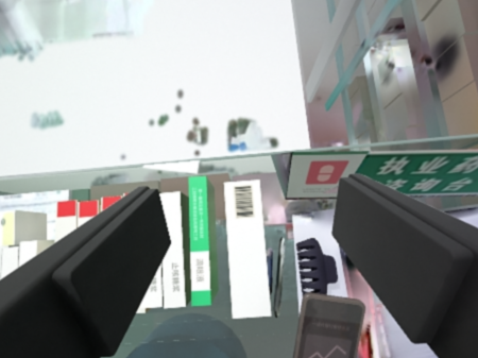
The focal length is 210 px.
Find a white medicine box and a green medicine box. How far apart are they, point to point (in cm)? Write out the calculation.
White medicine box: at (251, 237), depth ≈ 20.5 cm
Green medicine box: at (206, 285), depth ≈ 23.5 cm
Gap in the image plane ≈ 7.6 cm
Depth gap = 23.5 − 20.5 = 3.0 cm
Straight-line distance = √(gap in the image plane² + depth gap²) = √(7.6² + 3.0²) = 8.2 cm
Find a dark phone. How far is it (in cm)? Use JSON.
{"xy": [339, 339], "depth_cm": 25.2}
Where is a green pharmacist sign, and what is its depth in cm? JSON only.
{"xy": [305, 185], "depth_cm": 27.3}
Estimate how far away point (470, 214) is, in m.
0.29
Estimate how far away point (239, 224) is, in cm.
20.7
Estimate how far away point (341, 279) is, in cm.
29.1
